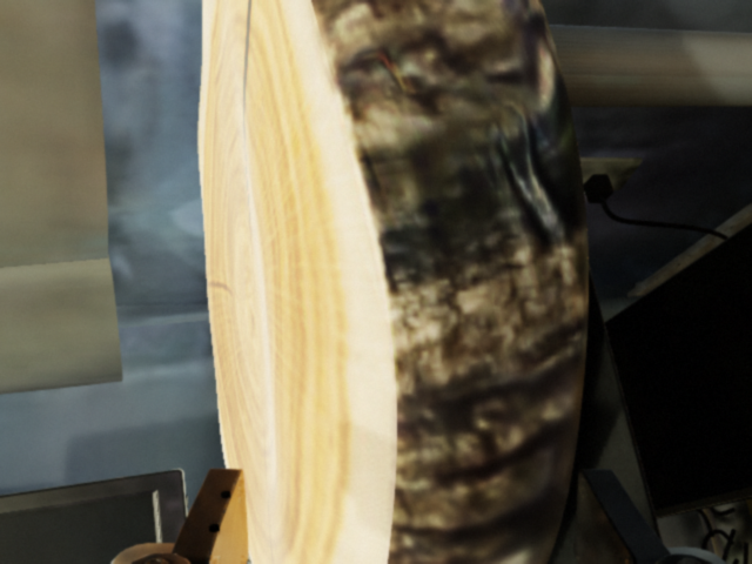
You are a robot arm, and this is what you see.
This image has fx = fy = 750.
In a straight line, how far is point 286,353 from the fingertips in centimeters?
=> Something like 6.6 centimeters.
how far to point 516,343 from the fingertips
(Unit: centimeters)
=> About 4.8 centimeters from point 516,343.
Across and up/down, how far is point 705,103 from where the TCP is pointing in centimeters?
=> Slide 17.7 centimeters to the right and 9.6 centimeters up.
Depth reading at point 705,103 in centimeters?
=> Around 41.9 centimeters.
